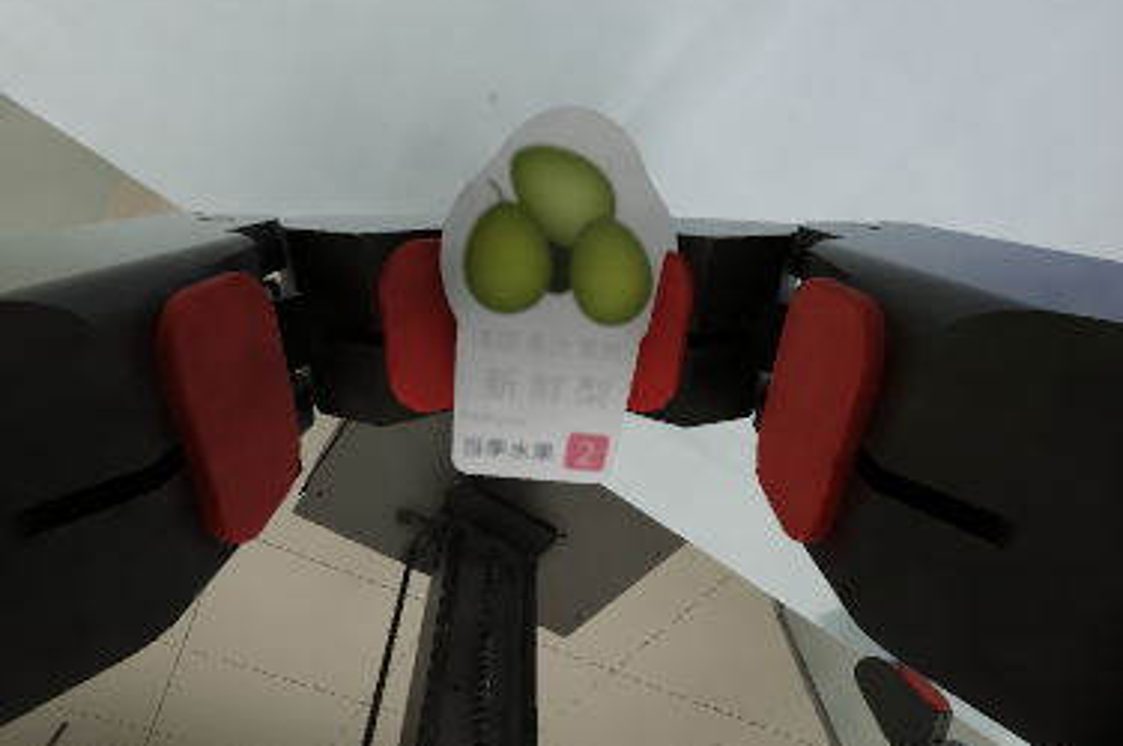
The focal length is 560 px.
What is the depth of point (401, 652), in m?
1.715
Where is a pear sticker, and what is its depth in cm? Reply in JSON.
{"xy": [595, 213], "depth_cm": 9.9}
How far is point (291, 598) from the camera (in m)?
1.568
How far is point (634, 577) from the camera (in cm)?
89.4
